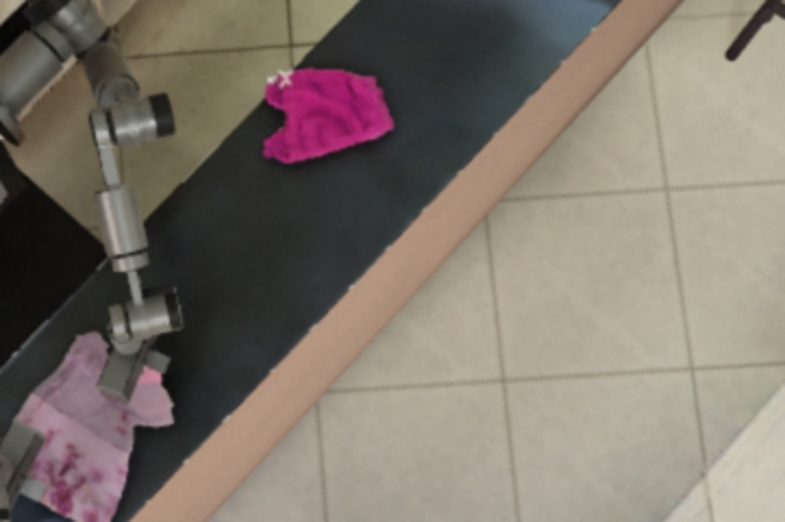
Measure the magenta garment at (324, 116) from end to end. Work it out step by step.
Physical size ~ 17.5 cm
Endpoints: (287, 116), (391, 116)
Size in the image = 391 - 287 = 104 px
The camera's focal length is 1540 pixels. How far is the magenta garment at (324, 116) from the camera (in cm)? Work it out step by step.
Distance = focal length * physical size / size in the image = 1540 * 17.5 / 104 = 259.1 cm
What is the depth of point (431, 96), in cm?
263.2
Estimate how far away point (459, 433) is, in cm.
349.8
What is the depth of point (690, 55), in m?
3.71
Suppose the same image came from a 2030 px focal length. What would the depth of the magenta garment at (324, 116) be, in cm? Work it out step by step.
Distance = focal length * physical size / size in the image = 2030 * 17.5 / 104 = 341.6 cm
